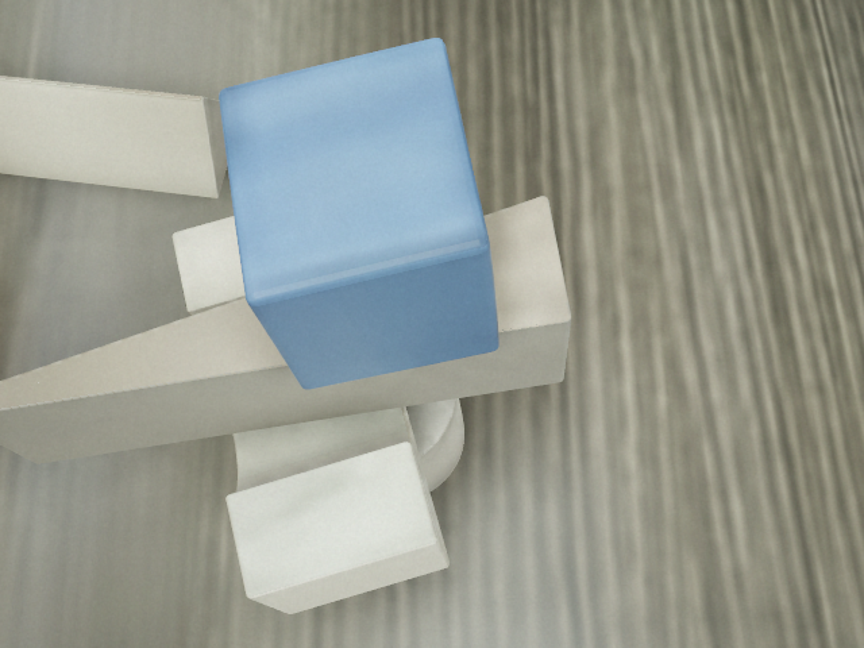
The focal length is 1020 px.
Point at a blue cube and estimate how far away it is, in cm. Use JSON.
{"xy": [390, 290], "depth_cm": 11.7}
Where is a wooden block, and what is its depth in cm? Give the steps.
Pixel: (357, 481)
Opposite edges: (232, 530), (429, 488)
Size in pixels = sqrt((429 - 232)^2 + (530 - 488)^2) = 201 px
True size ≈ 3.0 cm
Depth = focal length * true size / size in pixels = 1020 * 3.0 / 201 = 15.2 cm
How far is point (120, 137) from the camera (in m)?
0.231
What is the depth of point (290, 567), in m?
0.149
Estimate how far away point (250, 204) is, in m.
0.117
